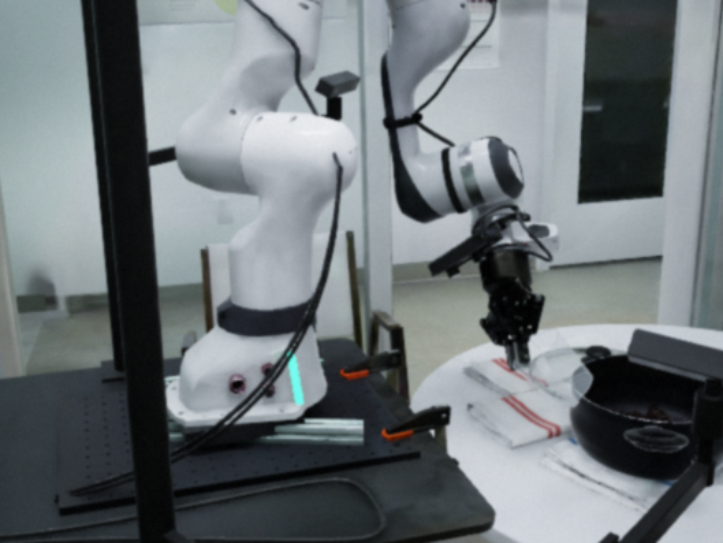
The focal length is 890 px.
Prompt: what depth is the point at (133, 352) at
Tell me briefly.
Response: Around 84.4 centimetres.

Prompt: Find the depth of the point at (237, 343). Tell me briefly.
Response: Roughly 116.2 centimetres.

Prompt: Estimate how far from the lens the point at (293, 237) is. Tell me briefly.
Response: Looks like 112.8 centimetres.

